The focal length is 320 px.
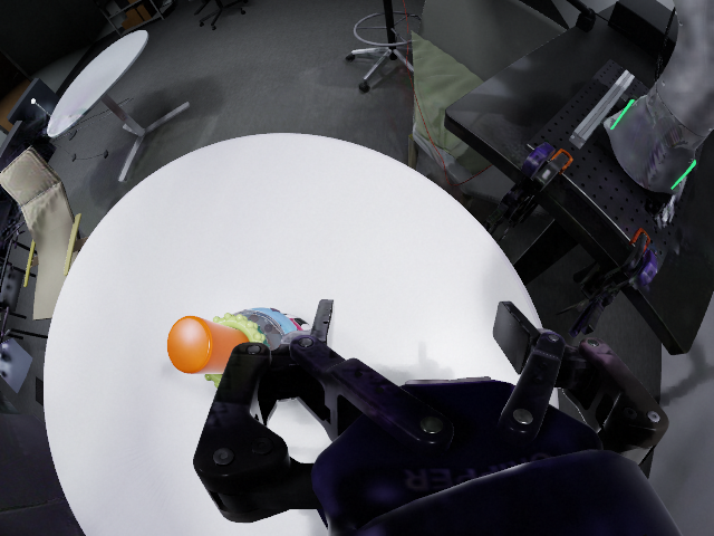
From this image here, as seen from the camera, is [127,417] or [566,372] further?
[127,417]

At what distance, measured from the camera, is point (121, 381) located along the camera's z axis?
395mm

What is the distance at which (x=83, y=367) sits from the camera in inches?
16.22

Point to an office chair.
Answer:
(393, 45)

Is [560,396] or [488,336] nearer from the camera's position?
[488,336]

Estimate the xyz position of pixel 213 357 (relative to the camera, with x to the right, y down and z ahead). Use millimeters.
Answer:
(-95, 60, 195)

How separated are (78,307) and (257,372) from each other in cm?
61.0

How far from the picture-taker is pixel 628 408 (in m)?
0.069

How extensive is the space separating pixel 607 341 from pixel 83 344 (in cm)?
190.0

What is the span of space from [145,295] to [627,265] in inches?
28.37

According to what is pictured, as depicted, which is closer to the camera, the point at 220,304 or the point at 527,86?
the point at 220,304

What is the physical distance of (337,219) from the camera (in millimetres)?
420

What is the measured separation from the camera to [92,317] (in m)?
0.438

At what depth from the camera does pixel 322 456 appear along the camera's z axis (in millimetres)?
70

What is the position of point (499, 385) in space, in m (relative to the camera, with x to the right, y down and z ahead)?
(0.046, 0.038, 0.093)

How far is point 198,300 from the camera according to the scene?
0.415 meters

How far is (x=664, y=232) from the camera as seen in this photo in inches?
14.38

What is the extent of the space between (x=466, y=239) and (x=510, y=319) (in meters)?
0.263
